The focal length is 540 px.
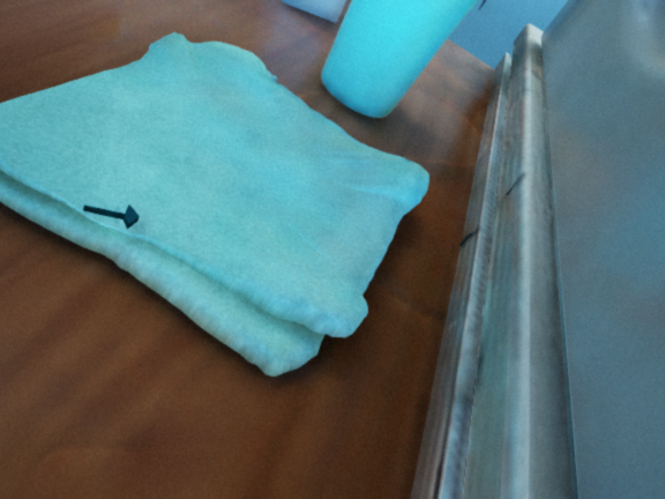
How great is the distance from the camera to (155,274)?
12.6 centimetres

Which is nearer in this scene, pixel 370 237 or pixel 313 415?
pixel 313 415

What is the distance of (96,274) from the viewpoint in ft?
0.409

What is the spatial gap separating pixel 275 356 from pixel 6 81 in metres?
0.113

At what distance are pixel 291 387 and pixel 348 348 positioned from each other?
0.076 feet

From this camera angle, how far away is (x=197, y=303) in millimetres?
126

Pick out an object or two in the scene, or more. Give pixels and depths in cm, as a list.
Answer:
- turquoise folded towel [271, 245]: 14.4 cm

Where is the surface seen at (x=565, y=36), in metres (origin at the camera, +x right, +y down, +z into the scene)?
(0.122, -0.112, 0.285)

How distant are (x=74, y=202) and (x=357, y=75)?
0.147 metres

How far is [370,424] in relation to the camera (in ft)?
0.437

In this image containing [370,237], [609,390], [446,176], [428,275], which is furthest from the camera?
[446,176]

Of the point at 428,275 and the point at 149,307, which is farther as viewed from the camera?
the point at 428,275

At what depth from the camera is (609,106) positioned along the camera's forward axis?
0.173 metres

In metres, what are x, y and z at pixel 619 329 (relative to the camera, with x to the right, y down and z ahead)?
(0.054, 0.015, 0.103)

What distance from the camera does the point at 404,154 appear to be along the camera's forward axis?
0.794 feet

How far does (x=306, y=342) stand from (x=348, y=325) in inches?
0.44

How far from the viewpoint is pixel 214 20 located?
0.243 m

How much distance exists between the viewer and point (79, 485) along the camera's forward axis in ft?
0.309
